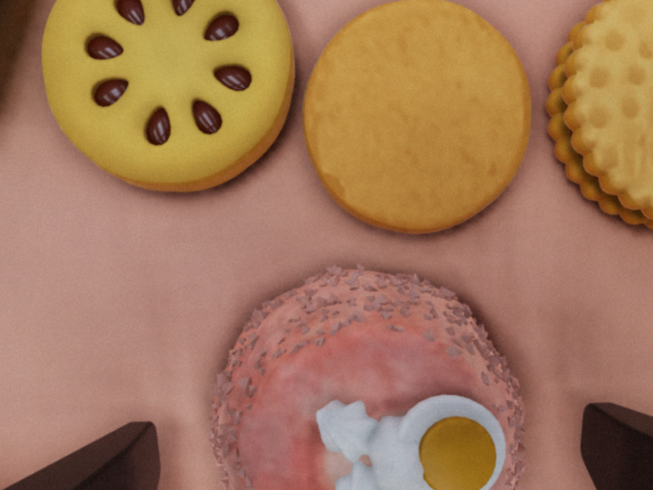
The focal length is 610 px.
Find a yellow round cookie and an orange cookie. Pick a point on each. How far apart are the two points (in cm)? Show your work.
Yellow round cookie: pixel (172, 51), depth ≈ 10.8 cm
Orange cookie: pixel (459, 92), depth ≈ 11.2 cm
Difference across the image ≈ 5.2 cm
Depth difference = 11.2 - 10.8 = 0.4 cm
Distance = √(difference across the image² + depth difference²) = √(5.2² + 0.4²) = 5.2 cm
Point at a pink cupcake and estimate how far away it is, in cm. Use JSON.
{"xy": [330, 409], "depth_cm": 8.7}
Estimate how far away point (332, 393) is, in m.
0.090
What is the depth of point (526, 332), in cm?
12.0
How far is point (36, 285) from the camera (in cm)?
12.0
